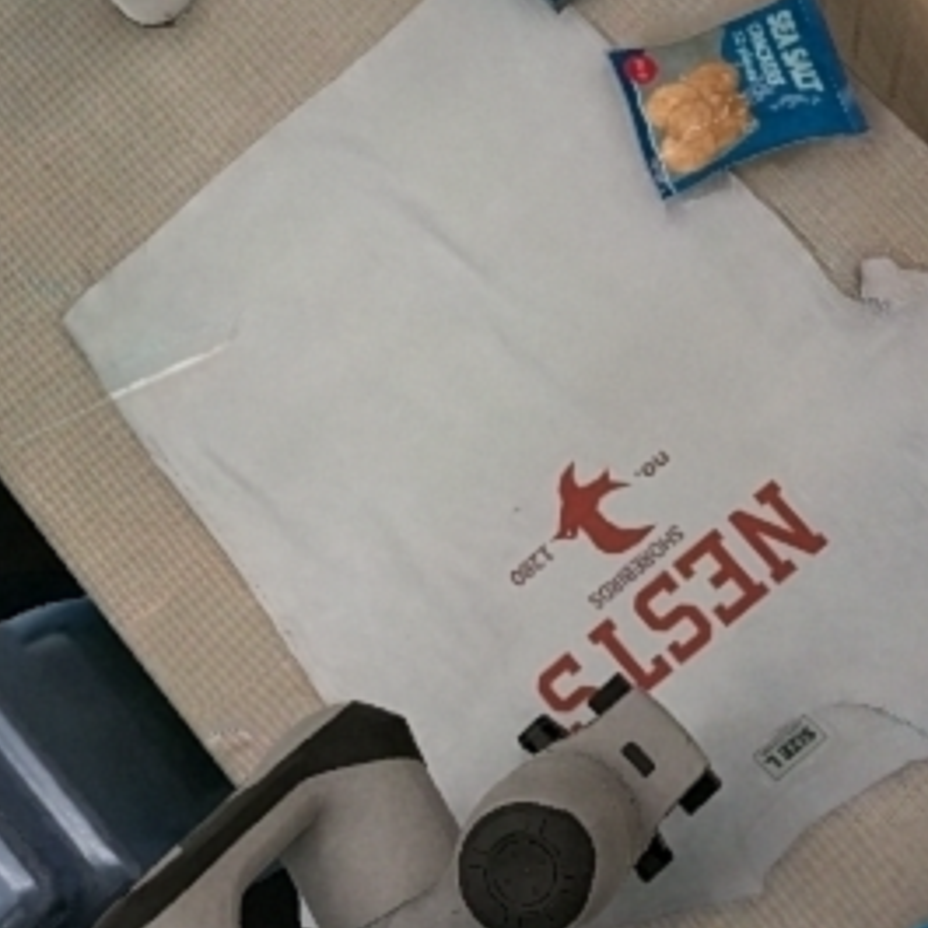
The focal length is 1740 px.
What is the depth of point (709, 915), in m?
1.245
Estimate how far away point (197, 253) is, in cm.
139.9
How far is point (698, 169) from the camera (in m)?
1.274
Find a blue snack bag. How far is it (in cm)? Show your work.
Position in the image: (775, 54)
Endpoints: (632, 126), (840, 57)
Size in pixels = sqrt((840 - 632)**2 + (126 - 57)**2) = 219 px
Physical size ~ 15.8 cm
Depth = focal length * physical size / size in pixels = 1740 * 15.8 / 219 = 125.5 cm
